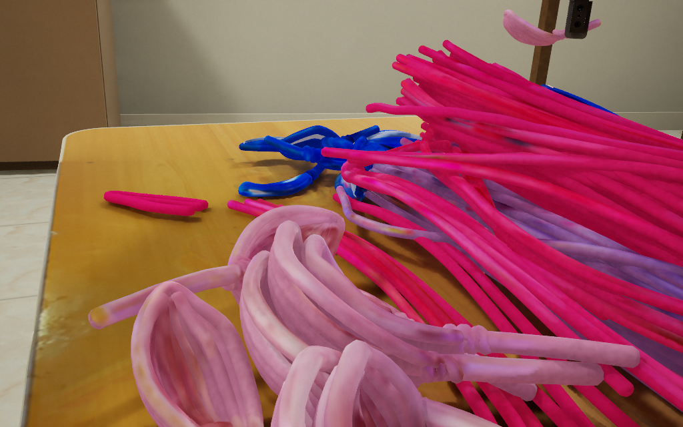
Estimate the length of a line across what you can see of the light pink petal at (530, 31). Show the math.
Actual size ≈ 6.1 cm
Edge pixels: (503, 21), (556, 41)
Size in the image = √((556 - 503)² + (41 - 21)²) = 57 px
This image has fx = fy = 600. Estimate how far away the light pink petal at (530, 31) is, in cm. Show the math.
Distance = focal length × actual size / size in the image = 600 × 6.1 / 57 = 64.2 cm
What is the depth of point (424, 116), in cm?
38.0
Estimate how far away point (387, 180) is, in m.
0.360
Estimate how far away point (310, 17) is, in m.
2.379
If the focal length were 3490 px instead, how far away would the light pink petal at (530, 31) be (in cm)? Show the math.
Distance = focal length × actual size / size in the image = 3490 × 6.1 / 57 = 373.5 cm
